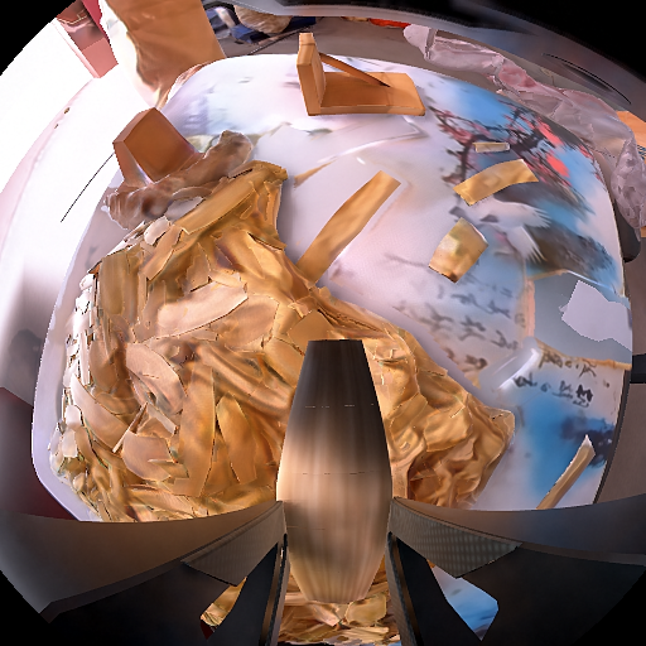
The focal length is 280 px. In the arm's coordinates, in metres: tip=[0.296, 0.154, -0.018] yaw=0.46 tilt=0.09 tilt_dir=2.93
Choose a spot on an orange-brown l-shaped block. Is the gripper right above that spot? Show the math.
Orange-brown l-shaped block: at (312, 77)
Spot straight below the gripper: (338, 457)
Offset right in the picture: about -0.016 m
Offset up in the picture: about 0.269 m
Picture right, in the arm's axes = (cos(yaw), sin(yaw)) = (cos(0.46), sin(0.46)) = (0.896, 0.444)
Picture up, in the arm's axes = (-sin(yaw), cos(yaw)) = (-0.444, 0.896)
Move = offset right * picture right + offset up * picture up = -0.016 * (0.896, 0.444) + 0.269 * (-0.444, 0.896) = (-0.134, 0.234) m
Goal = tip + move = (0.296, 0.154) + (-0.134, 0.234) = (0.162, 0.388) m
Distance to move = sqrt((-0.134)^2 + 0.234^2) = 0.270 m
Lined up (within 0.02 m)? 0.270 >= 0.02, so no
